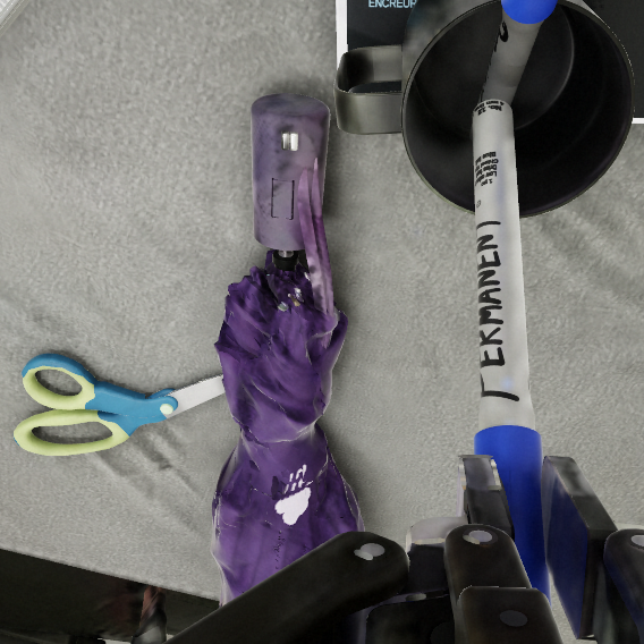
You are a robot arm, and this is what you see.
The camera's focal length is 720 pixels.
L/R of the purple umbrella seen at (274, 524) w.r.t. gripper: left
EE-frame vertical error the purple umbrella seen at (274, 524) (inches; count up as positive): -5.9
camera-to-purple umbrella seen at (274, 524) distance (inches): 18.7
